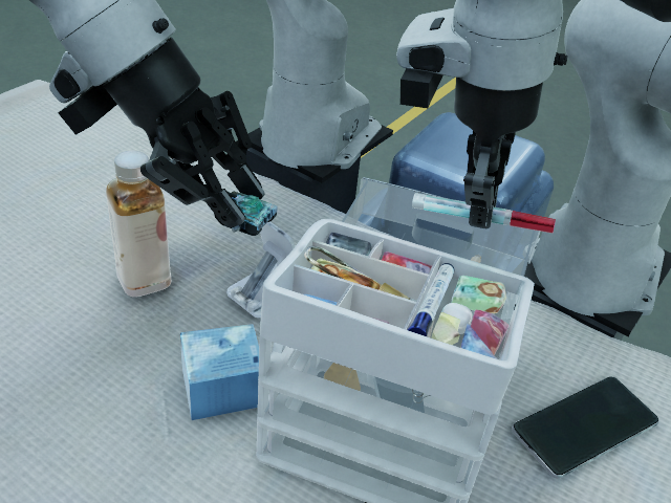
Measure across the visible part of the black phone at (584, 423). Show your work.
Actual size: about 7.9 cm
Opposite edges: (569, 396), (602, 455)
Size in the image = sqrt((602 - 569)^2 + (455 - 396)^2) = 68 px
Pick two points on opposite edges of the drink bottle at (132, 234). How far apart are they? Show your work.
Actual size: about 6.7 cm
Opposite edges: (112, 237), (166, 230)
Size in the image = sqrt((166 - 112)^2 + (237 - 230)^2) = 54 px
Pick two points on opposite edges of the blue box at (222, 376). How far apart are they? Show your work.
Actual size: about 9.4 cm
Opposite edges: (217, 328), (227, 413)
Size in the image = sqrt((227 - 217)^2 + (413 - 328)^2) = 86 px
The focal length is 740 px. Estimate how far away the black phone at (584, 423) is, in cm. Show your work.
Depth = focal length * actual size / size in the image = 740 * 7.9 / 68 = 86.0 cm
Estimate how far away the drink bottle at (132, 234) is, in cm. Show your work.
Depth = focal length * actual size / size in the image = 740 * 6.7 / 54 = 91.8 cm
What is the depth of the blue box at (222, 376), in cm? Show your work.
Depth = focal length * actual size / size in the image = 740 * 9.4 / 86 = 80.9 cm
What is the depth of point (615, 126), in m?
0.847
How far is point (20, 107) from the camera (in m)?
1.261
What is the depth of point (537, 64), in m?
0.601
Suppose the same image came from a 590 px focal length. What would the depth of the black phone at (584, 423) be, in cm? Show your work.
Depth = focal length * actual size / size in the image = 590 * 7.9 / 68 = 68.5 cm
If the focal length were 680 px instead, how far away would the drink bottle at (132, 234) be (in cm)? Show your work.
Depth = focal length * actual size / size in the image = 680 * 6.7 / 54 = 84.4 cm
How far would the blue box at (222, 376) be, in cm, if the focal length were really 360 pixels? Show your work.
Depth = focal length * actual size / size in the image = 360 * 9.4 / 86 = 39.3 cm
